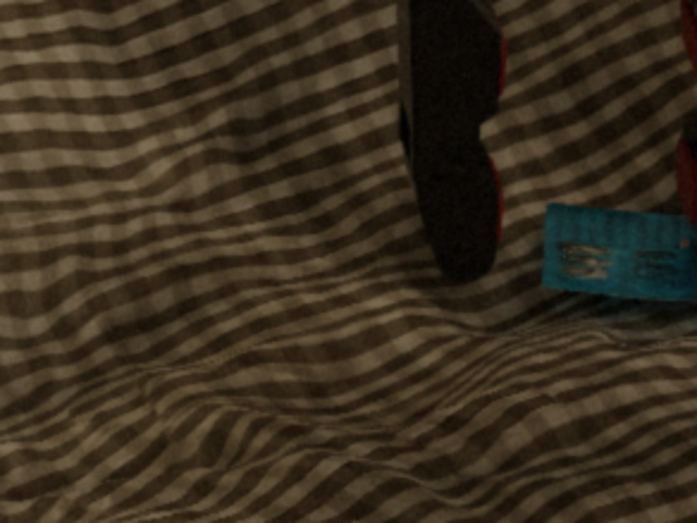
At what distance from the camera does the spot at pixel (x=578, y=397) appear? About 1.37 m
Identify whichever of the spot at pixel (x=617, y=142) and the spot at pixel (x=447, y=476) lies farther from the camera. The spot at pixel (x=617, y=142)
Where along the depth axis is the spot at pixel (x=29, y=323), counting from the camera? About 1.49 m
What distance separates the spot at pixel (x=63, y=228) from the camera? About 1.52 m
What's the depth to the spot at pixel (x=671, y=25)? About 1.62 m
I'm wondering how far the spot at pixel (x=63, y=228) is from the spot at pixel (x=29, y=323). About 0.05 m
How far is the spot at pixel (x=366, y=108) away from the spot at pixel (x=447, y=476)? About 0.30 m
